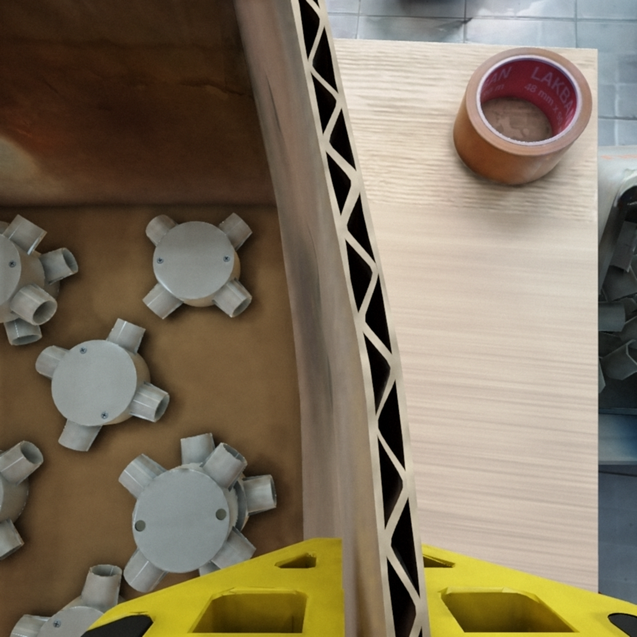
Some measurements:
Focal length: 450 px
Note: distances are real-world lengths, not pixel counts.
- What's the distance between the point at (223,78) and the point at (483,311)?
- 0.259 metres.
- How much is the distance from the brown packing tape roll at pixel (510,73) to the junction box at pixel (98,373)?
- 0.408 metres.
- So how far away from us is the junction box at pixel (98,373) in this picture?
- 0.333 metres.
